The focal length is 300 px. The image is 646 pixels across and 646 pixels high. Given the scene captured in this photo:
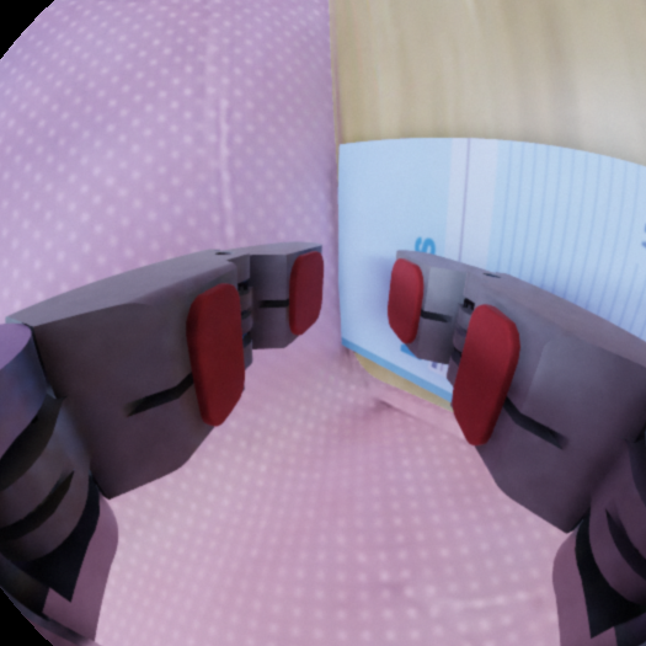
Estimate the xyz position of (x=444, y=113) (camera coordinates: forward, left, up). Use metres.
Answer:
(0.118, -0.059, 0.106)

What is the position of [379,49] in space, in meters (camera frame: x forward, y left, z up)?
(0.128, -0.029, 0.165)

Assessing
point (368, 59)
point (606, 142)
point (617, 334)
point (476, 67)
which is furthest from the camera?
point (368, 59)

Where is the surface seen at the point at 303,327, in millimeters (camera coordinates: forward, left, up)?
(117, 8, -2)

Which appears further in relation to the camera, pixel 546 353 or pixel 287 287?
pixel 287 287

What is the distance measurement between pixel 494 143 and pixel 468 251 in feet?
0.176

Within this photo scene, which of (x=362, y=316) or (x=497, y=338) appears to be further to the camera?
(x=362, y=316)

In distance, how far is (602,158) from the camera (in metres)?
0.066

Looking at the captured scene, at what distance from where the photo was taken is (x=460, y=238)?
5.14 inches

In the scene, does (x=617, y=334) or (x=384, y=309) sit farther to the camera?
(x=384, y=309)

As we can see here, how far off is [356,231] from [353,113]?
8.0cm

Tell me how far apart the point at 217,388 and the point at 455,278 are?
3.08 inches

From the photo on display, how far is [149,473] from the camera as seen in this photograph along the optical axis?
5.0 cm

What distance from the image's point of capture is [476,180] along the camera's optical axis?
0.371 feet

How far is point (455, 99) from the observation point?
109 millimetres

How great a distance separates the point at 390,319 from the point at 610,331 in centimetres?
9.3

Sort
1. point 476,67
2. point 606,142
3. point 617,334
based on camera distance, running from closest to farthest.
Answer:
point 617,334 → point 606,142 → point 476,67

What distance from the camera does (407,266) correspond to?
108 millimetres

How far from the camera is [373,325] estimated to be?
20.1 centimetres

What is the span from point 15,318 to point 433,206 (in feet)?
0.524

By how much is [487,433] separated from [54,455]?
3.01 inches

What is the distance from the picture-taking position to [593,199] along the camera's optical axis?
0.075 meters

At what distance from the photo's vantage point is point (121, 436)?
0.044m
